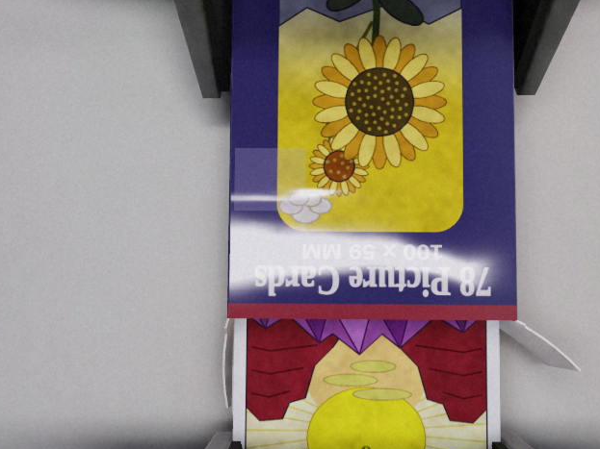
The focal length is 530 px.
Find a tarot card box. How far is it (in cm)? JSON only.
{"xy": [381, 162], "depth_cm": 11.0}
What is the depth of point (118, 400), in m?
0.137
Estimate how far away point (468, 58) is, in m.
0.111
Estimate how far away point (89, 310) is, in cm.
13.8
